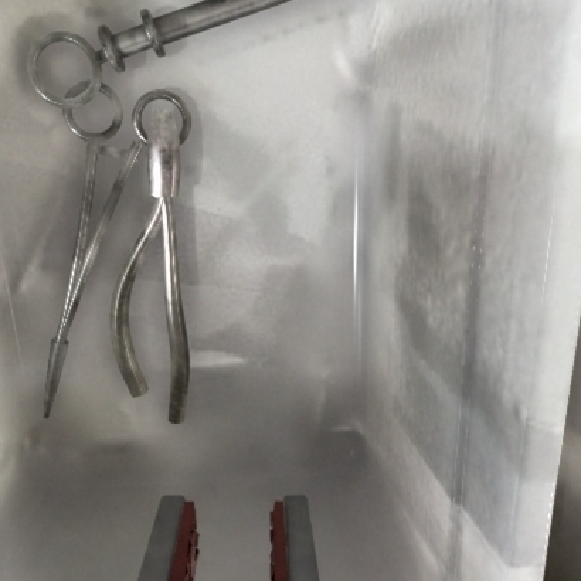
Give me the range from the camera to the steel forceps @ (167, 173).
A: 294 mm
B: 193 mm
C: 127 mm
B
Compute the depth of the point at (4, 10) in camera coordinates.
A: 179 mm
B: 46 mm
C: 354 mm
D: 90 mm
A
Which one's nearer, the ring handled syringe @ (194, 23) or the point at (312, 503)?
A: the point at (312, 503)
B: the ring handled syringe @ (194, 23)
B
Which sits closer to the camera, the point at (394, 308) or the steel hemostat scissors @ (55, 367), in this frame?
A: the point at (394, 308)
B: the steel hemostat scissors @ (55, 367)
A
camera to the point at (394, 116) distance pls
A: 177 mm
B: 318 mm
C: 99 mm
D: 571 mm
A
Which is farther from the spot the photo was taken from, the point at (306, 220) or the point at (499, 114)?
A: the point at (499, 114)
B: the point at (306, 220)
B
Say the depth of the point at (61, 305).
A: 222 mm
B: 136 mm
A
